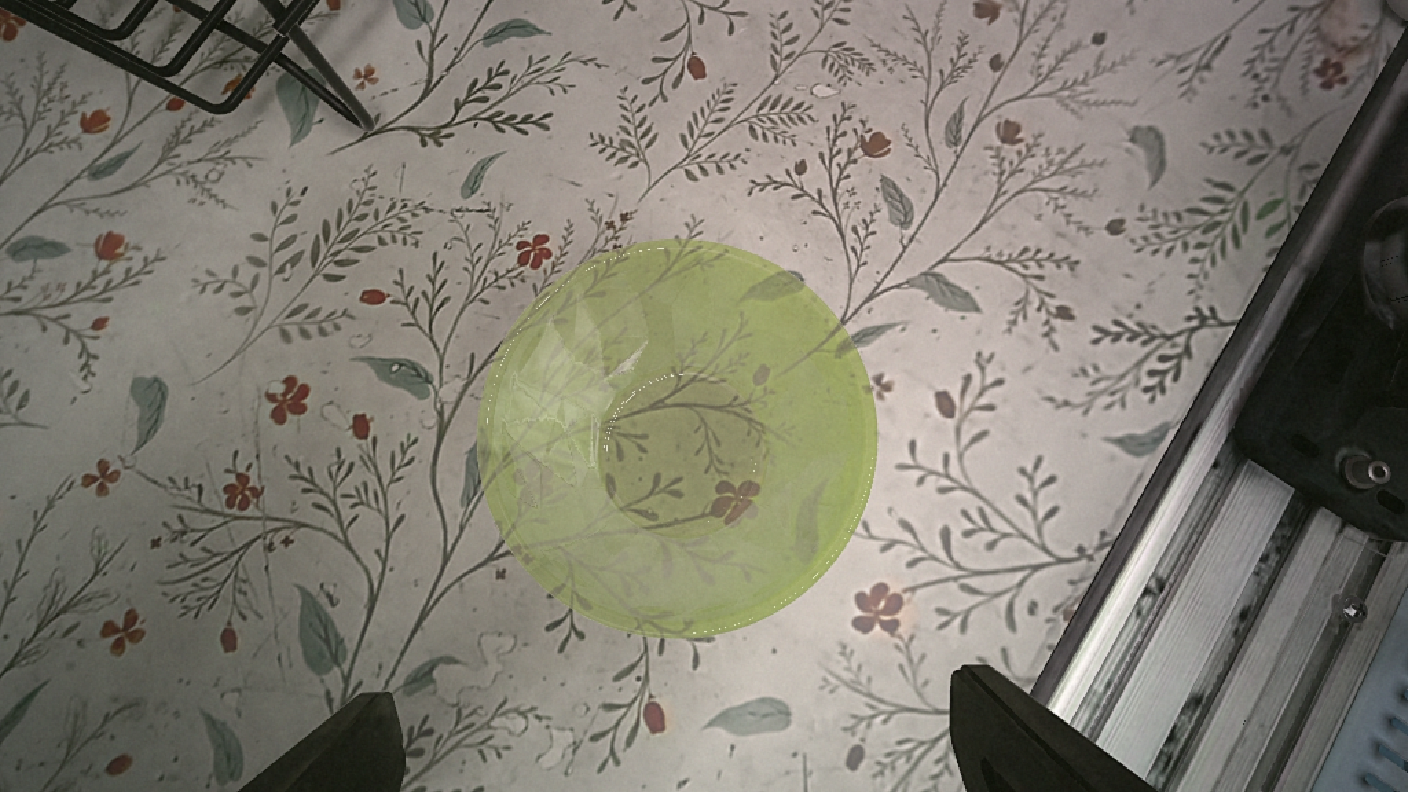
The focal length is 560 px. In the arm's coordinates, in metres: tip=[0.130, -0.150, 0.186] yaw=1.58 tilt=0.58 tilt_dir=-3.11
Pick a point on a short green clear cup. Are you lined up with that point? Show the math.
Short green clear cup: at (701, 486)
Where the gripper would land: (687, 590)
Offset right in the picture ≈ 0.006 m
Offset up in the picture ≈ 0.037 m
Picture right, in the arm's axes = (cos(yaw), sin(yaw)) = (cos(1.58), sin(1.58)) = (-0.009, 1.000)
Picture up, in the arm's axes = (-sin(yaw), cos(yaw)) = (-1.000, -0.009)
Move = offset right · picture right + offset up · picture up = 0.006 · (-0.009, 1.000) + 0.037 · (-1.000, -0.009) = (-0.037, 0.006) m
Goal = tip + move = (0.130, -0.150) + (-0.037, 0.006) = (0.093, -0.144) m
Length of the move = √((-0.037)² + 0.006²) = 0.037 m
Lined up (within 0.02 m)? 0.037 ≥ 0.02, so no
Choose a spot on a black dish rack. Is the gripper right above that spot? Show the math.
Black dish rack: at (79, 36)
Where the gripper would land: (687, 590)
Offset right in the picture ≈ -0.162 m
Offset up in the picture ≈ 0.162 m
Picture right, in the arm's axes = (cos(yaw), sin(yaw)) = (cos(1.58), sin(1.58)) = (-0.009, 1.000)
Picture up, in the arm's axes = (-sin(yaw), cos(yaw)) = (-1.000, -0.009)
Move = offset right · picture right + offset up · picture up = -0.162 · (-0.009, 1.000) + 0.162 · (-1.000, -0.009) = (-0.161, -0.163) m
Goal = tip + move = (0.130, -0.150) + (-0.161, -0.163) = (-0.031, -0.313) m
Length of the move = √((-0.161)² + (-0.163)²) = 0.229 m
Lined up (within 0.02 m)? 0.229 ≥ 0.02, so no
